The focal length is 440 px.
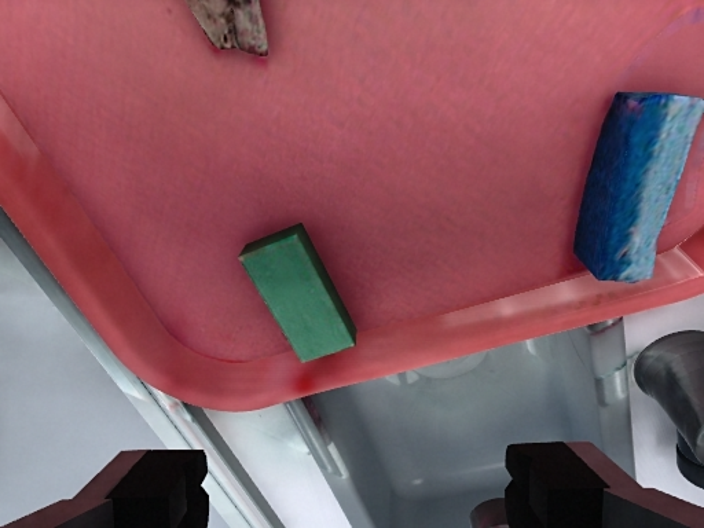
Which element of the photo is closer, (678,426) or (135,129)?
(135,129)

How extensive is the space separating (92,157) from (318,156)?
3.74 inches

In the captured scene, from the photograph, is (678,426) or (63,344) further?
(63,344)

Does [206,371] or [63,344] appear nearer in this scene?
[206,371]

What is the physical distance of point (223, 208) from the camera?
19.0 cm

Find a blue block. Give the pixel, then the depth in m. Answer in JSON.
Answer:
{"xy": [605, 238], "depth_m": 0.165}

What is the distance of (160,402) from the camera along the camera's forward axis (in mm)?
244

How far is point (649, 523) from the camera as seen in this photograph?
60 mm

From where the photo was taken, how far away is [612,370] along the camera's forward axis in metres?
0.222

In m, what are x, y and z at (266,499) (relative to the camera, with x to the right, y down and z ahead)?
(-0.058, 0.159, 0.293)

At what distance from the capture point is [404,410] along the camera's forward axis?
1.079 ft

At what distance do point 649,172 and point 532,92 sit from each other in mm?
50

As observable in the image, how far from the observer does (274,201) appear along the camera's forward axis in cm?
18.7

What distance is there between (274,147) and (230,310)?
3.32 inches

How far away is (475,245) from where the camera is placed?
0.191 m

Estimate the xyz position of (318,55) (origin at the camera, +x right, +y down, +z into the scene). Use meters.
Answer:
(-0.012, -0.076, 0.160)

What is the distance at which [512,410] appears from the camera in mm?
323

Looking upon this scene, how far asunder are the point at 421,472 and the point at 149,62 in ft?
1.122

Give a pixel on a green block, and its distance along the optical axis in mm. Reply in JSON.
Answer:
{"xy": [288, 285], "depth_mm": 190}
